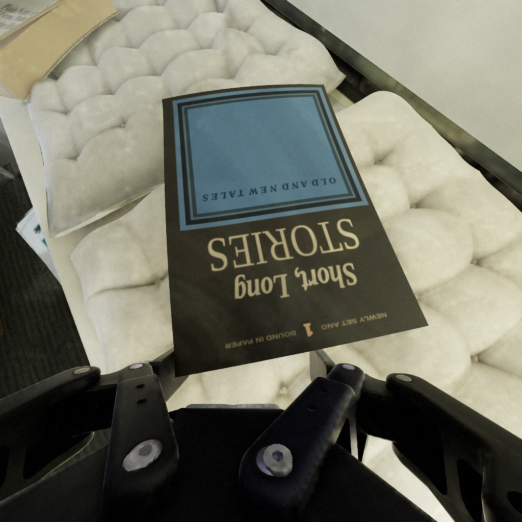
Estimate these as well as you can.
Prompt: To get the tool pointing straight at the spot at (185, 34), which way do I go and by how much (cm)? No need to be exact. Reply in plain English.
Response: Aiming the tool tip at the spot at (185, 34) without moving forward requires 10 cm left and 40 cm up.

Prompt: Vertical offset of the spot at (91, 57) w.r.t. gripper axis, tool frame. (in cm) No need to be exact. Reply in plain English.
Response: In the eye-in-hand camera, the up/down gap between the gripper's aim and the spot at (91, 57) is 37 cm up.

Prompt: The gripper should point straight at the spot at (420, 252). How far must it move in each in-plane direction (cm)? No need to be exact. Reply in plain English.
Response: Getting the TCP in line with the spot at (420, 252) takes 14 cm right and 8 cm up.

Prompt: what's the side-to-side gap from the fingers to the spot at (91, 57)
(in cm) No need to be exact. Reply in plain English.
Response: Lining my fingers up with the spot at (91, 57) takes a sideways move of 24 cm left.

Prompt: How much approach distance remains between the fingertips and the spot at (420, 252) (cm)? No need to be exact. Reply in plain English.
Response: Projected onto the approach axis, the distance from the fingertips to the spot at (420, 252) comes to 2 cm.

